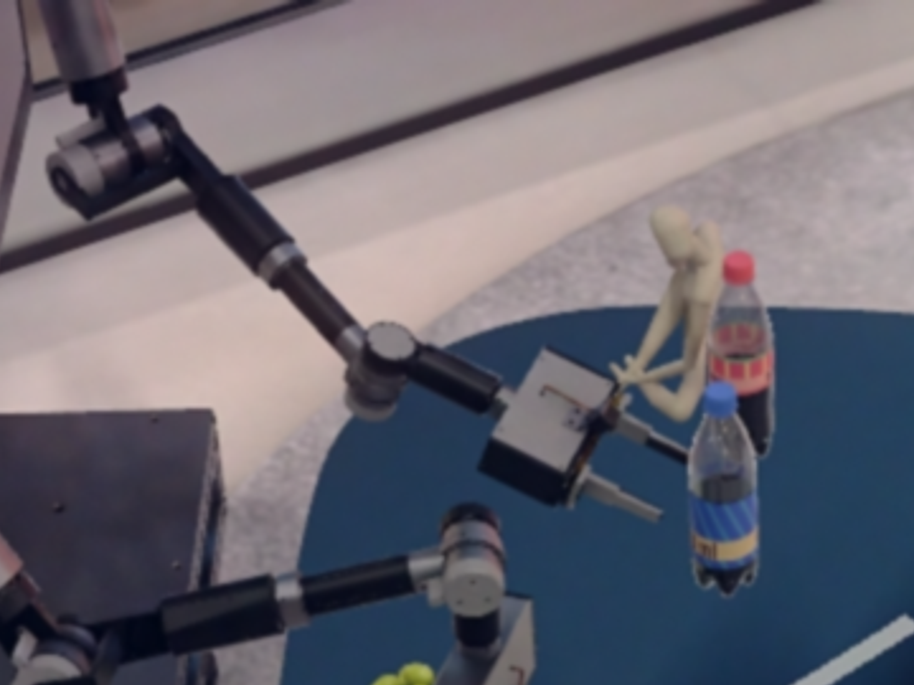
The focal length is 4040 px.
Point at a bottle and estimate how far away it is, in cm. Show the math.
Position in the image: (712, 468)
Opposite edges: (690, 501), (756, 499)
Size in pixels = √((756 − 690)² + (501 − 499)²) = 66 px
True size ≈ 6.1 cm
Depth = focal length × true size / size in pixels = 4040 × 6.1 / 66 = 373.4 cm
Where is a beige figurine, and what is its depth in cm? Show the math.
Position in the image: (702, 257)
Opposite edges: (650, 402), (699, 223)
Size in pixels = √((699 − 650)² + (402 − 223)²) = 186 px
True size ≈ 19.1 cm
Depth = focal length × true size / size in pixels = 4040 × 19.1 / 186 = 414.9 cm
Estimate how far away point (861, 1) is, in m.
5.394
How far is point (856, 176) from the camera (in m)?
5.068
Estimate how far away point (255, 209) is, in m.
3.951
